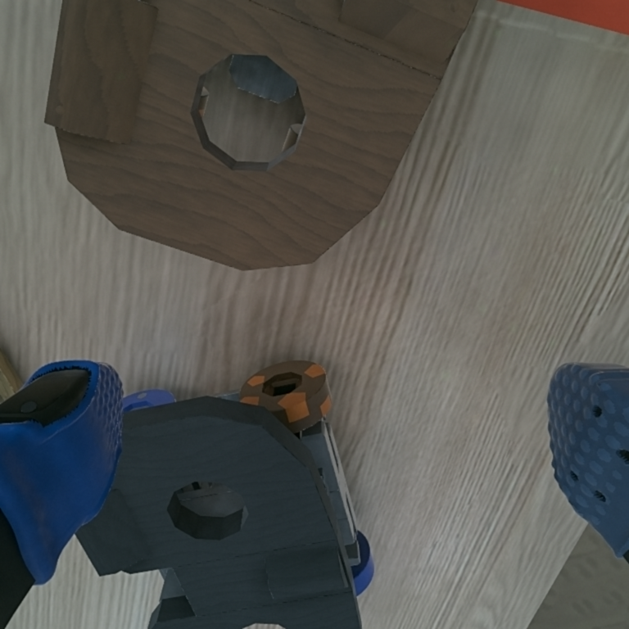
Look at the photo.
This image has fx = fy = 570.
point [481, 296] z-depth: 0.222 m.
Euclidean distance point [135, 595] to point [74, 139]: 0.252 m.
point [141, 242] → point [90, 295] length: 0.031 m.
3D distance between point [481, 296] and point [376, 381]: 0.055 m.
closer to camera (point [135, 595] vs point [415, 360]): Point [415, 360].
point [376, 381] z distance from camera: 0.240 m.
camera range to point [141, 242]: 0.211 m.
